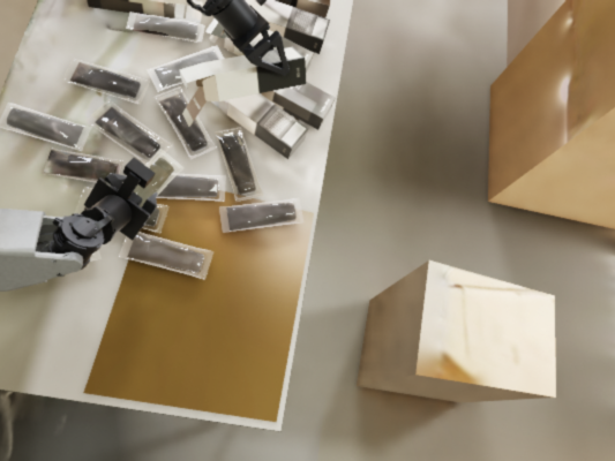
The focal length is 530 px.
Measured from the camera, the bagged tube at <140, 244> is 1.01 metres away.
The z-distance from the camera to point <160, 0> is 1.16 metres.
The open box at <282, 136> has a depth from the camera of 1.11 metres.
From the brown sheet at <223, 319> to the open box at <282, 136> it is 0.39 metres.
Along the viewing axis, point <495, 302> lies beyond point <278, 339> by 0.35 metres.
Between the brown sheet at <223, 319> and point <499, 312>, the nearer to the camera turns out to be the brown sheet at <223, 319>.
